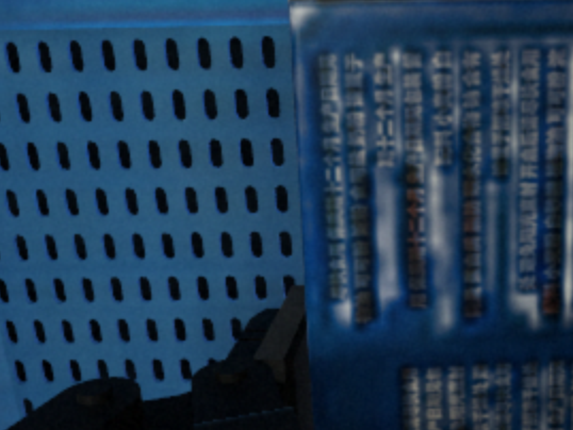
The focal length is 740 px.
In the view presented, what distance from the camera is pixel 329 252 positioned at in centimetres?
11.0

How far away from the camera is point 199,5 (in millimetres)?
176

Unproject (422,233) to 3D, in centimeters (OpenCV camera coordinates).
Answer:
(2.0, 0.3, 10.7)

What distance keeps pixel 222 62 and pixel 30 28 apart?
0.045m

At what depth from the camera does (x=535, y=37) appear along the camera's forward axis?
98mm

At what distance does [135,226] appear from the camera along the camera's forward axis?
7.77 inches

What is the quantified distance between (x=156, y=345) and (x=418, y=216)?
11.9 cm

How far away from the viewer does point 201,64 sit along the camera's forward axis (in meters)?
0.186

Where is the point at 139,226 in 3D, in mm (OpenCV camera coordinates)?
(-36, 3, 197)

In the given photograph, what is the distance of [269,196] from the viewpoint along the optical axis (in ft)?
0.619

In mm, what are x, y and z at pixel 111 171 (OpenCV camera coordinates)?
(-42, -11, 194)

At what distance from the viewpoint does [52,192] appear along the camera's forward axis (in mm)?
198

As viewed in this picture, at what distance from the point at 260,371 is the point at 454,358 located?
0.097 feet

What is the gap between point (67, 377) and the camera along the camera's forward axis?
21.5cm

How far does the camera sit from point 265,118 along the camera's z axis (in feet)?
0.598
